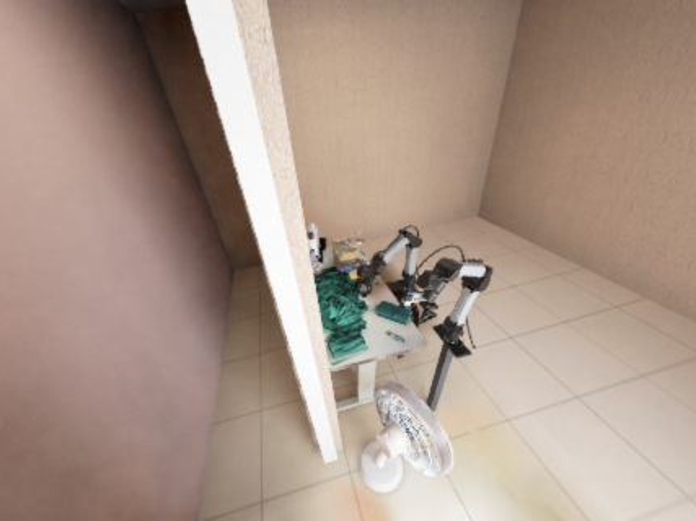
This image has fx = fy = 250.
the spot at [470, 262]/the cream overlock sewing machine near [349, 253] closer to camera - the spot at [470, 262]
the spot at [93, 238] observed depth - 979 millimetres
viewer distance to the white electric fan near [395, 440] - 1238 millimetres
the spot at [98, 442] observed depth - 807 millimetres
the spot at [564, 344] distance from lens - 2181 millimetres
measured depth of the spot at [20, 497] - 559 millimetres
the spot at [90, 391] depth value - 816 millimetres
